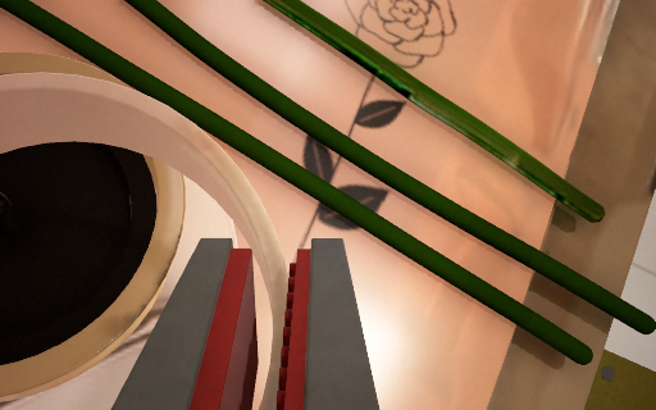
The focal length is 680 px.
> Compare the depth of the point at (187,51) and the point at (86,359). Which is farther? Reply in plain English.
I'd go with the point at (187,51).
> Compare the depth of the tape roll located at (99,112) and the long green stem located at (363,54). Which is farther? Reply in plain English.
I'd go with the long green stem.
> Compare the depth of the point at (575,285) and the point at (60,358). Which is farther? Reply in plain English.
I'd go with the point at (575,285).
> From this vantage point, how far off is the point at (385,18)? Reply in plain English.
That's 26.3cm.
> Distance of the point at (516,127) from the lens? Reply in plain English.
I'd say 26.1cm.
